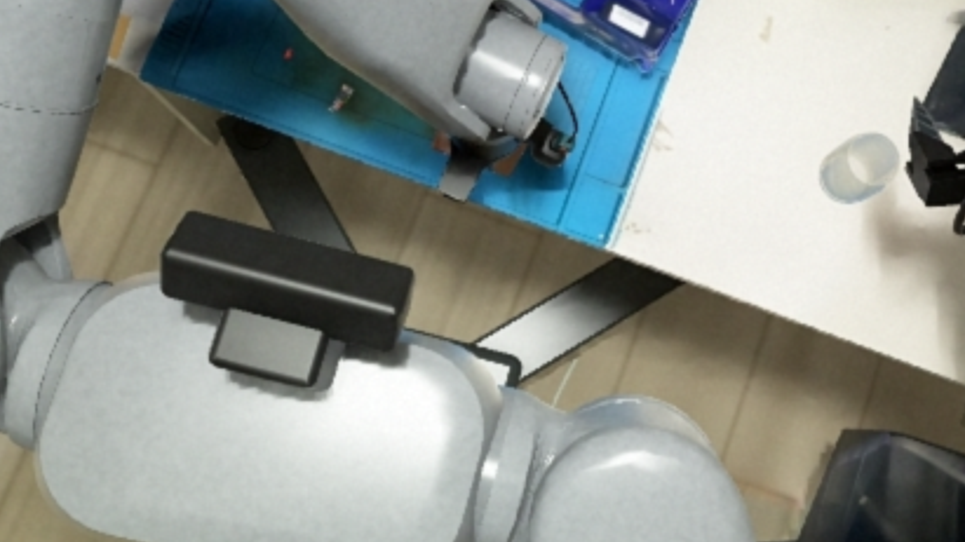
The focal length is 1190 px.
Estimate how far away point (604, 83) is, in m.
1.15
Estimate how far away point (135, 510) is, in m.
0.58
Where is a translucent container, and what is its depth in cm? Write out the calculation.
Position in the image: (867, 153)
Endpoints: (842, 140), (875, 194)
Size in pixels = √((875 − 842)² + (194 − 140)²) = 63 px
True size ≈ 5.8 cm
Depth = focal length × true size ÷ size in pixels = 1190 × 5.8 ÷ 63 = 109.6 cm
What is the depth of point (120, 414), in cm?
58.3
